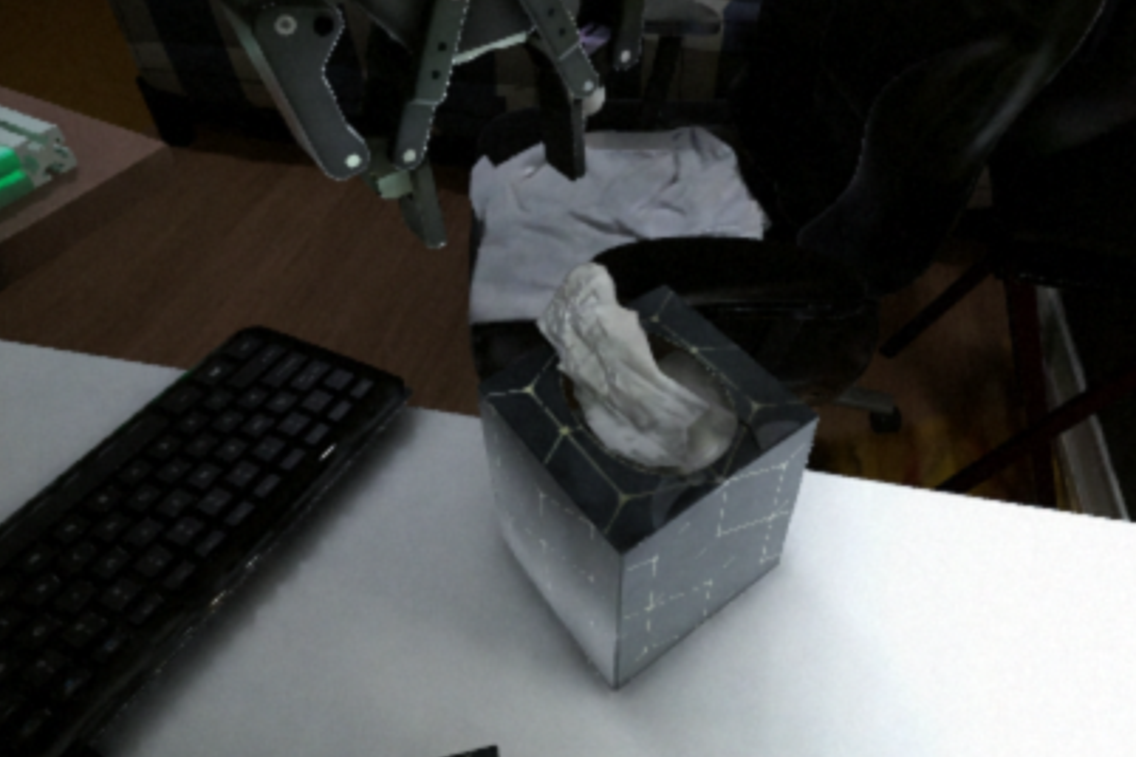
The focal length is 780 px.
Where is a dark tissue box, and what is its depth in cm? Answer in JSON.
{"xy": [696, 478], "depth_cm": 32.6}
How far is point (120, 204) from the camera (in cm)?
69.0
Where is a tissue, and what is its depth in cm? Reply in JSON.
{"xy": [580, 337], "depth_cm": 36.6}
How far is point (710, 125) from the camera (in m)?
1.37
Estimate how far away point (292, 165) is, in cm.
193.5
